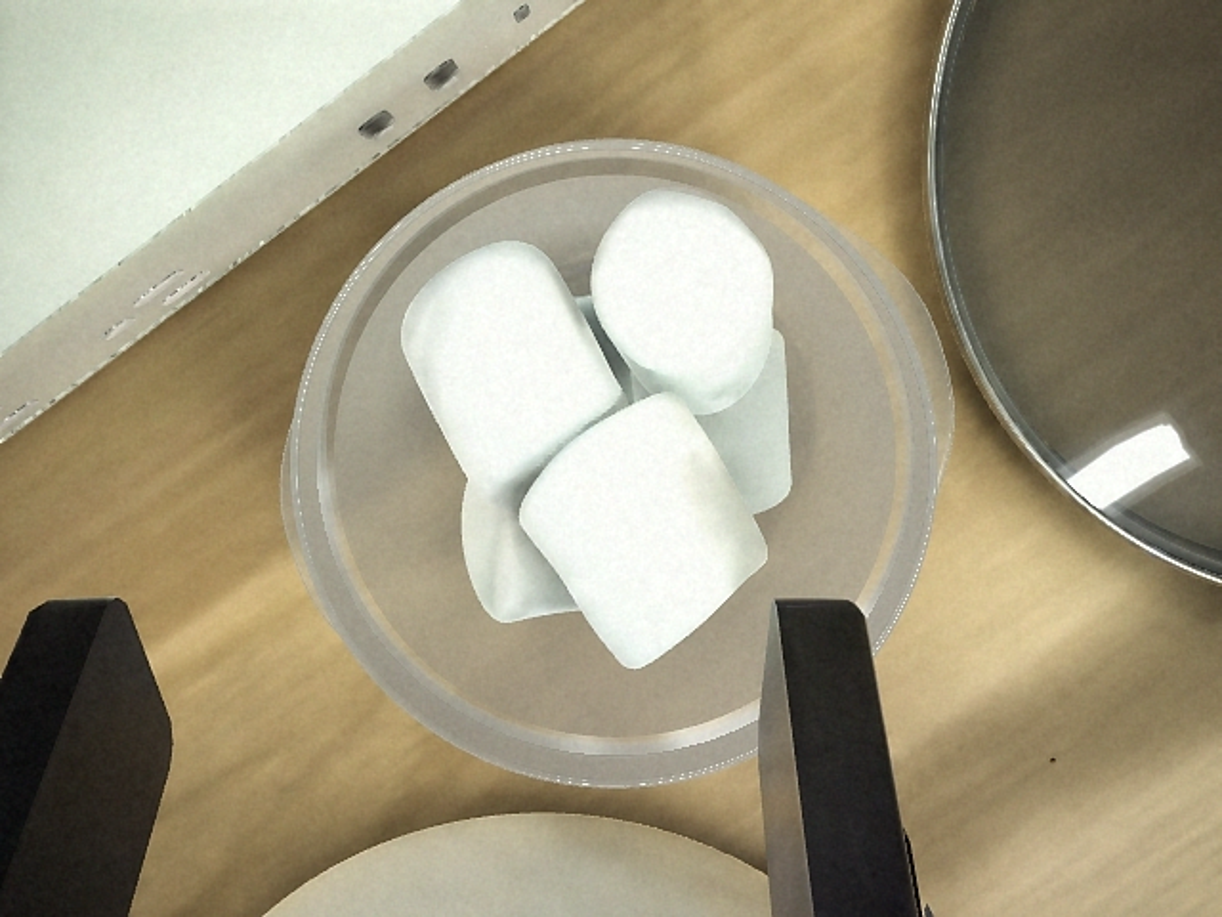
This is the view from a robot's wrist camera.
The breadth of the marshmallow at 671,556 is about 0.029 metres.
